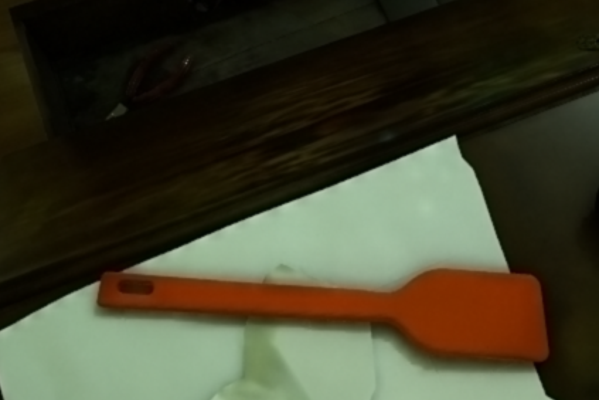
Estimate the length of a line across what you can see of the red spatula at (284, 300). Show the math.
True span ~ 26.0 cm
Opposite edges: (99, 287), (544, 319)
Span in the image = sqrt((544 - 99)**2 + (319 - 287)**2) = 446 px
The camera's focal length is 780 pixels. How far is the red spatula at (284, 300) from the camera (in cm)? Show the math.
Depth = focal length * true span / span in the image = 780 * 26.0 / 446 = 45.5 cm
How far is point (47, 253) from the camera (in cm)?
49.0
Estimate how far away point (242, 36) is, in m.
0.96
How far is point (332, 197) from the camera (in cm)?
48.3
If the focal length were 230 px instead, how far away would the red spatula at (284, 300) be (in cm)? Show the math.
Depth = focal length * true span / span in the image = 230 * 26.0 / 446 = 13.4 cm
